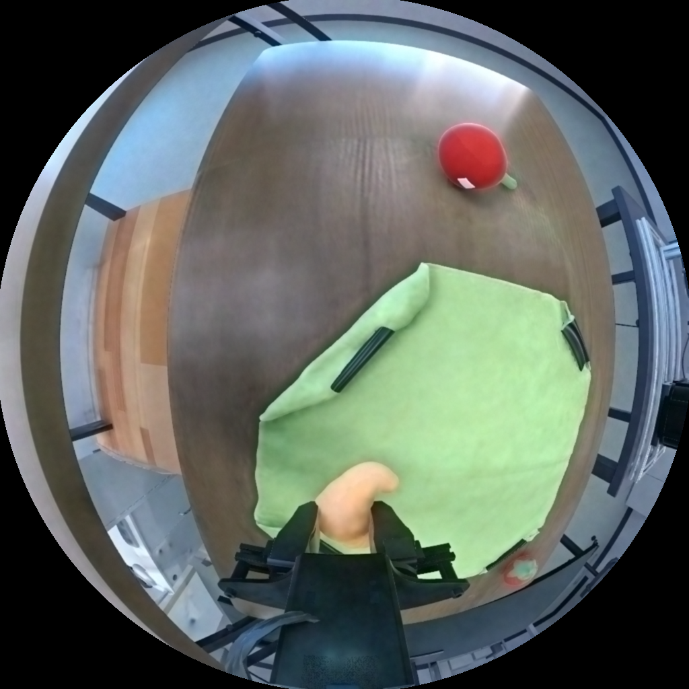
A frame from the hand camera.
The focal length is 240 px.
3D dist the toy croissant near (346,501) to the surface at (229,265)	0.161 m.
the red toy radish near (465,144) depth (from camera)	0.100 m.
farther one between the surface at (229,265) and the toy croissant near (346,501)	The surface at (229,265).
the red toy radish near (465,144) → the surface at (384,356) length	0.149 m.
the surface at (312,217) distance from viewpoint	0.145 m.
the surface at (202,346) distance to camera	0.146 m.
est. distance the surface at (312,217) to the surface at (202,346)	0.115 m.
